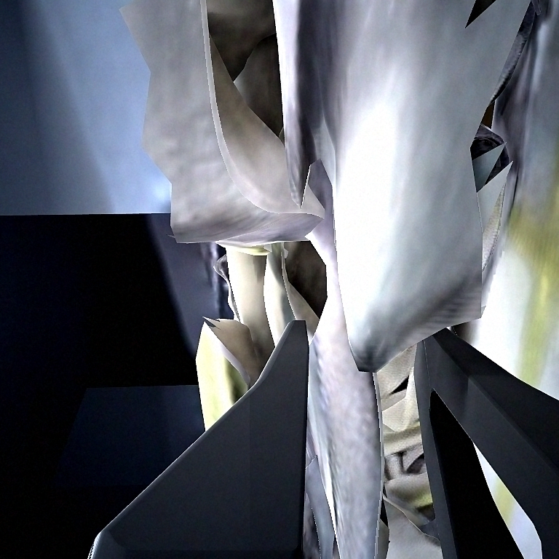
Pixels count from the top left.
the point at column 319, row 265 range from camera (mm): 186
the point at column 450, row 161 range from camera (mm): 94
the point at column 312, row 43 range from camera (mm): 111
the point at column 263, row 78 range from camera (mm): 152
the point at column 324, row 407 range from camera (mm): 173
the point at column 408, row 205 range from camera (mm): 96
